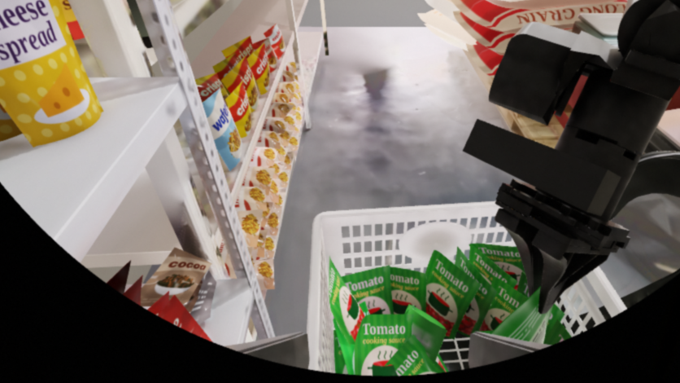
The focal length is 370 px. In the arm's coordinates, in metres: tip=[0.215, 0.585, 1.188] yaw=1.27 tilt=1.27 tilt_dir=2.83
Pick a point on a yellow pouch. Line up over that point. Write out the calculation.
Yellow pouch: at (25, 28)
Where the gripper would land: below the image
Error right in the image: about -0.312 m
Error up in the image: about 0.260 m
Image right, in the arm's axes = (cos(yaw), sin(yaw)) = (cos(1.27), sin(1.27)) = (0.296, 0.955)
Image up, in the arm's axes = (-sin(yaw), cos(yaw)) = (-0.955, 0.296)
Move = error right * image right + error up * image up = -0.312 * (0.296, 0.955) + 0.260 * (-0.955, 0.296) = (-0.341, -0.221) m
New position = tip + move = (0.215, 0.585) + (-0.341, -0.221) = (-0.126, 0.364) m
Length of the move = sqrt((-0.341)^2 + (-0.221)^2) = 0.406 m
Already lined up (within 0.02 m)? 0.406 >= 0.02, so no
